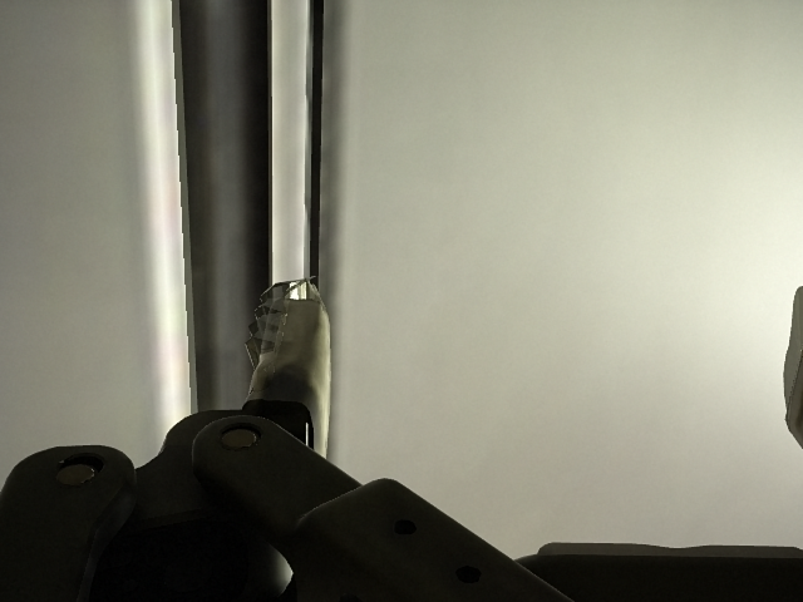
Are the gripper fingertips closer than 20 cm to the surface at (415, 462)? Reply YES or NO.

YES.

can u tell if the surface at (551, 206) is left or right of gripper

Right.

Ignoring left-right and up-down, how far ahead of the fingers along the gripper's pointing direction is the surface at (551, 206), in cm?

~6.3 cm.

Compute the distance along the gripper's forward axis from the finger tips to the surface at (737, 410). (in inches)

~4.5 in.

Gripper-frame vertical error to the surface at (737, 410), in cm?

Down: 9.0 cm.

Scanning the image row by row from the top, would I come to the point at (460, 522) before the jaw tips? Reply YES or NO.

NO.

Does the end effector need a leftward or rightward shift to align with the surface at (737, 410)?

Right.

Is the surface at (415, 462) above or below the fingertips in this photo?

Below.

